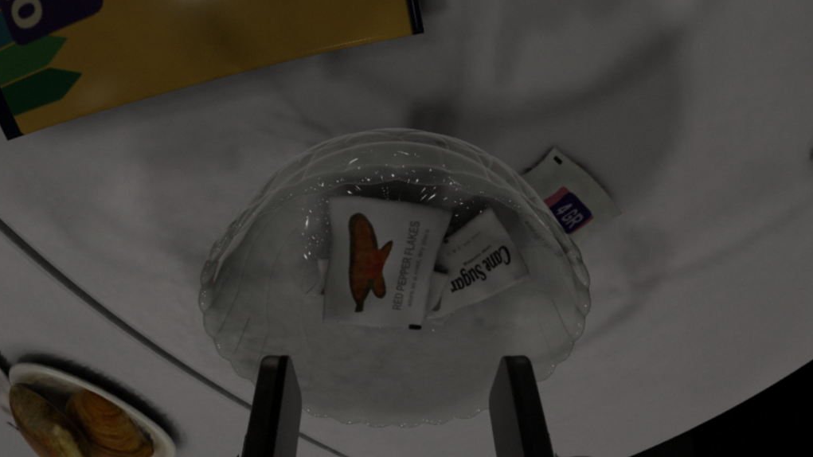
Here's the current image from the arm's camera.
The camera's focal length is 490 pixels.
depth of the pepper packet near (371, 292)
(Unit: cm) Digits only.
18.5
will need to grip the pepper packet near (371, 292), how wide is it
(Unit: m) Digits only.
0.040
